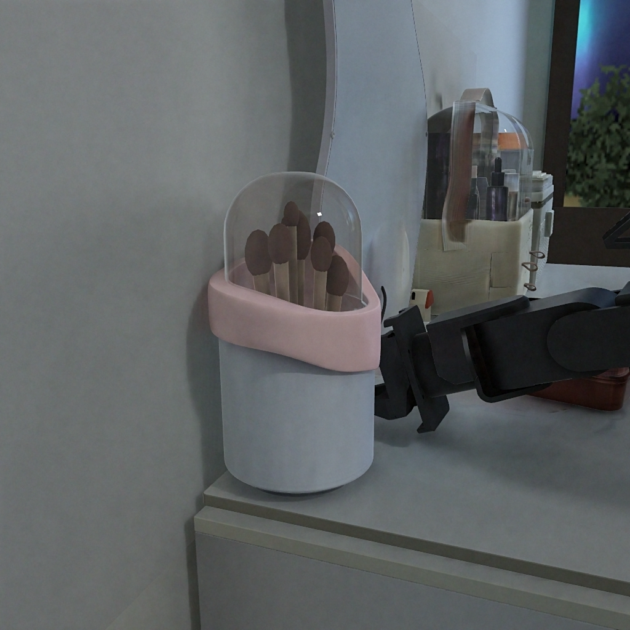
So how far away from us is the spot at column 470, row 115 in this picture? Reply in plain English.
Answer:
Close to 91.2 cm.
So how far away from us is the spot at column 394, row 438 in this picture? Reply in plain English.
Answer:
Close to 58.2 cm.
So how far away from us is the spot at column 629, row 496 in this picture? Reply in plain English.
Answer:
Close to 48.0 cm.
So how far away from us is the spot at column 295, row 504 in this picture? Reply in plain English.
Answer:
Close to 47.4 cm.
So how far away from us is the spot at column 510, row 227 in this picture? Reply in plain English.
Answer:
Close to 93.3 cm.
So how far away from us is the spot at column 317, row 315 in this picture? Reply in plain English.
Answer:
Close to 42.9 cm.
